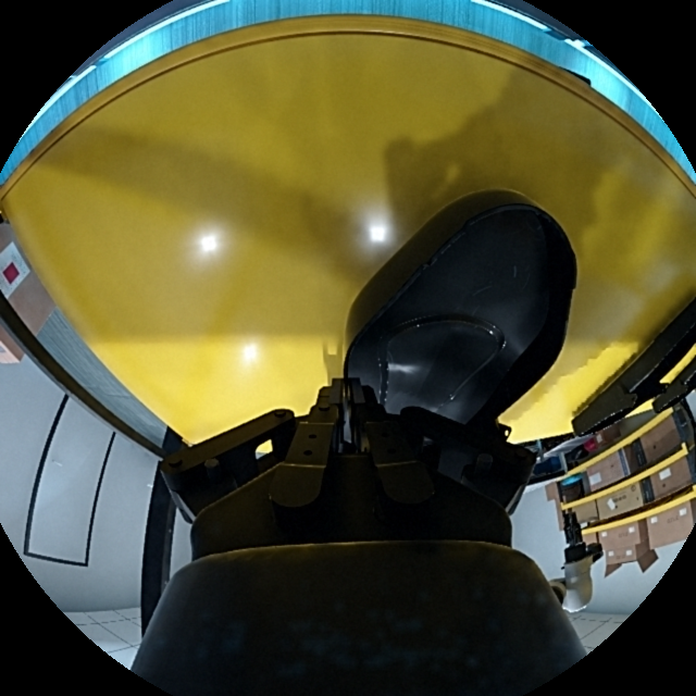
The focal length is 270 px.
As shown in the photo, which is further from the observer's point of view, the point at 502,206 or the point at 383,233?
the point at 383,233

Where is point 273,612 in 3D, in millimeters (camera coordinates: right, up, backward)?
(-7, -25, -15)

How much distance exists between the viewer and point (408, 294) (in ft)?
0.424

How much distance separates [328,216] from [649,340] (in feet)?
1.357

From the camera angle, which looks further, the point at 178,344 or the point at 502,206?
the point at 178,344

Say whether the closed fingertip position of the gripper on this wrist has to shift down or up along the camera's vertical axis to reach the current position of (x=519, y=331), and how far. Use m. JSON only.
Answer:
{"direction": "up", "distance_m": 0.039}

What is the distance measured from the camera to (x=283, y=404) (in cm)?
27.8

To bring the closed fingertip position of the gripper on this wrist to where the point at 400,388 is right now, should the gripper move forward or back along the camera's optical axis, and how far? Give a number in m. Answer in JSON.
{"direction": "forward", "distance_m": 0.064}

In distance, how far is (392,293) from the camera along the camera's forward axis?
3.91 inches

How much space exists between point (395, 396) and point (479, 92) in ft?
0.720

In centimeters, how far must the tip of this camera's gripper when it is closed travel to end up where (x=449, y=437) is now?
7.4

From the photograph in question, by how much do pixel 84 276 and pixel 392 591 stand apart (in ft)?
0.851

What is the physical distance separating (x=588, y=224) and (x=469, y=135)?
0.331 ft

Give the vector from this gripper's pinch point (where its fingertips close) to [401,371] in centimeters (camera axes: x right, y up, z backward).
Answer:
(4.0, 1.2, -4.0)

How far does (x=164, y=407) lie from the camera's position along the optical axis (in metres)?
0.307

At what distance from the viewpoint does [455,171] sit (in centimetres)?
10.1

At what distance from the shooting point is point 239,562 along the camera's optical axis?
2.2 cm

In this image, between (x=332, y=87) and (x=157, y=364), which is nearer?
(x=332, y=87)

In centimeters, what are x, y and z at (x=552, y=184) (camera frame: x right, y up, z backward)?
(11.0, 8.8, -9.5)

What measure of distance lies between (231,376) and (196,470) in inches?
7.14

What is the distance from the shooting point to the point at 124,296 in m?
0.156

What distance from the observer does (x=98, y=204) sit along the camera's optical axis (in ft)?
0.318

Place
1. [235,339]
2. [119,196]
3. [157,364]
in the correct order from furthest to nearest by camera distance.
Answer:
1. [157,364]
2. [235,339]
3. [119,196]

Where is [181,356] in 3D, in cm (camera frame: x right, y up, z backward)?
(-15.4, -0.8, -21.5)

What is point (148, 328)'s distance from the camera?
0.186 m

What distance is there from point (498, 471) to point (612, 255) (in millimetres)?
187

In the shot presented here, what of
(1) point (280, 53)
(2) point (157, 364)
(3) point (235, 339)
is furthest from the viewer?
(2) point (157, 364)
